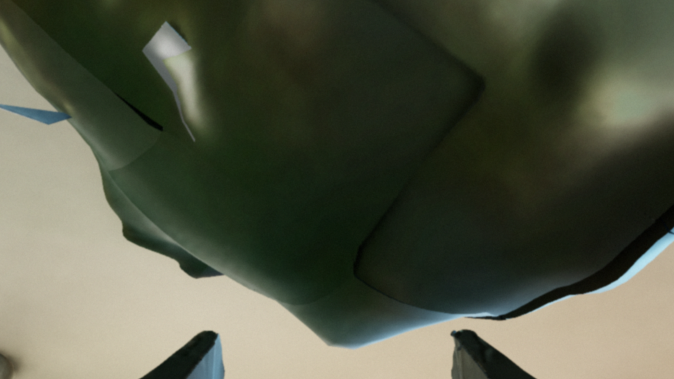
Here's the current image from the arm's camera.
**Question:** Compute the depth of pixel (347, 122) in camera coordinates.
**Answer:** 19.6 cm

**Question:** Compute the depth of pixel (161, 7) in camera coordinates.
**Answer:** 17.8 cm

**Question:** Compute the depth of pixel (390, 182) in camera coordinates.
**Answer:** 21.4 cm

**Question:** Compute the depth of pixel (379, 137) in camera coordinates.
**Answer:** 20.4 cm

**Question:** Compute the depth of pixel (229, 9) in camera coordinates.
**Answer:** 17.2 cm

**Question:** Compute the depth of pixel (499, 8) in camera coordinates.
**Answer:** 17.9 cm

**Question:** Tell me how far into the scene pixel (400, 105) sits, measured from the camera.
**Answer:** 19.8 cm

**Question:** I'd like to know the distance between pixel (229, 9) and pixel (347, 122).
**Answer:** 5.3 cm

